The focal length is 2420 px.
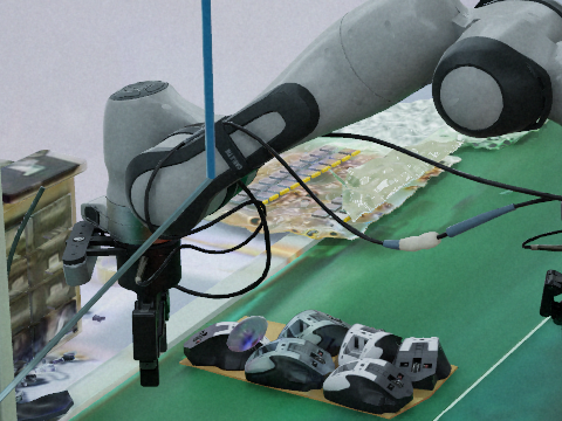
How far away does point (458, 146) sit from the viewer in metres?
3.814

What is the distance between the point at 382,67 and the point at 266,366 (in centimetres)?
70.2

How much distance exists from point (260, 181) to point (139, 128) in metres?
1.042

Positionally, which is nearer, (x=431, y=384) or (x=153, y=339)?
(x=153, y=339)

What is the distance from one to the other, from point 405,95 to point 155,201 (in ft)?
0.971

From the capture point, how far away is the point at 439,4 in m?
2.491

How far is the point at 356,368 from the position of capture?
305.6 cm

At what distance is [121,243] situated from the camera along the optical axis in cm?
277.8

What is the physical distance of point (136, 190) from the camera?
261.9 centimetres

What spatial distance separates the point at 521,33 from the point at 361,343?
795 millimetres

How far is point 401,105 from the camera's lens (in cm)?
407.2

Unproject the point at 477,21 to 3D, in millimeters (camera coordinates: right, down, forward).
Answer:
(202, -195, 2494)

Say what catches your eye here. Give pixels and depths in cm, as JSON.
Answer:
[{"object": "mouse", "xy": [269, 364], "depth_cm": 310.3}, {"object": "brown cardboard sheet", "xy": [417, 393], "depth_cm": 308.9}]

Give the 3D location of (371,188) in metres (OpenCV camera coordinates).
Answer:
(0.136, -0.032, 3.627)

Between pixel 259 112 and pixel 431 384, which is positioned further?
pixel 431 384

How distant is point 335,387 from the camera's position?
3.058m

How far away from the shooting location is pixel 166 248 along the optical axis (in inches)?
108.98

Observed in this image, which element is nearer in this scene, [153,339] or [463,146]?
[153,339]
